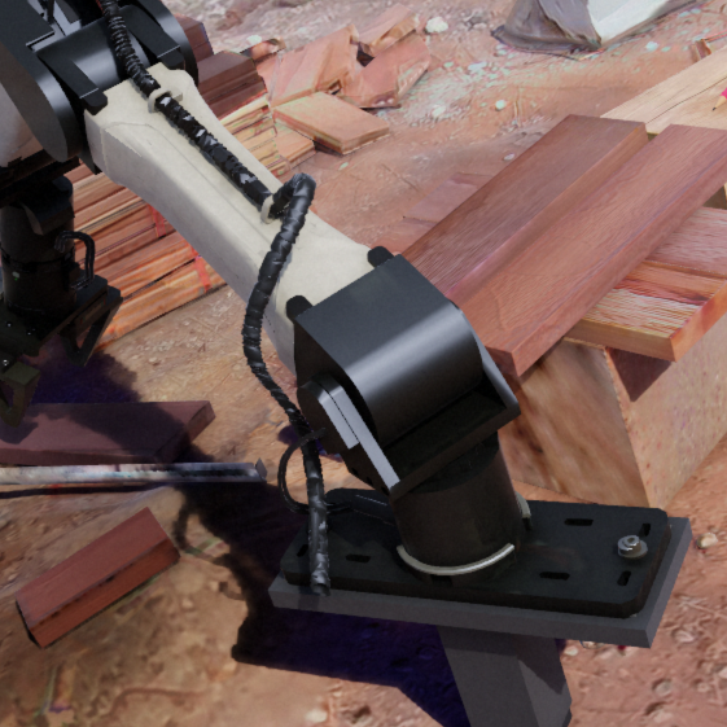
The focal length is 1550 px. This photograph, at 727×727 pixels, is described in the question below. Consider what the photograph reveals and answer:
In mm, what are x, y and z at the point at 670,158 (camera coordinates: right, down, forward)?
(199, -133, 1010)

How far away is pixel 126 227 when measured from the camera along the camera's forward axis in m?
1.413

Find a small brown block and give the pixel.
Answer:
[119, 560]

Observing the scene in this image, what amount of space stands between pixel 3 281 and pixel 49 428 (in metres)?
0.154

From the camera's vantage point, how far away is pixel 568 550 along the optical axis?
2.549ft

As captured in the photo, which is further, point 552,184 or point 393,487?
point 552,184

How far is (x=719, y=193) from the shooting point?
3.753ft

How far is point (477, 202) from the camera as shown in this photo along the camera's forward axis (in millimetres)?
1038

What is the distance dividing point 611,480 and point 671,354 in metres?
0.140

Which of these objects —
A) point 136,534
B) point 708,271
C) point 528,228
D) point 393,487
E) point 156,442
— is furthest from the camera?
point 156,442

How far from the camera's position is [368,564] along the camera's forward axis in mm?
811

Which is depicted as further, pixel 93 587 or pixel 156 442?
pixel 156 442

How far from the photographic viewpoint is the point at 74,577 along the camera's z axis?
1077 millimetres

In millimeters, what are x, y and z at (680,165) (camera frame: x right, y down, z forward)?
(203, -127, 999)

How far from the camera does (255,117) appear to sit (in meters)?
1.436

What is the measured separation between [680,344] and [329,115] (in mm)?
842

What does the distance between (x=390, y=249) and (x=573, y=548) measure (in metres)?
0.340

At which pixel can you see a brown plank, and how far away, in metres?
(519,325), 0.901 metres

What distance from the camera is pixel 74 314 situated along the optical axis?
1216 millimetres
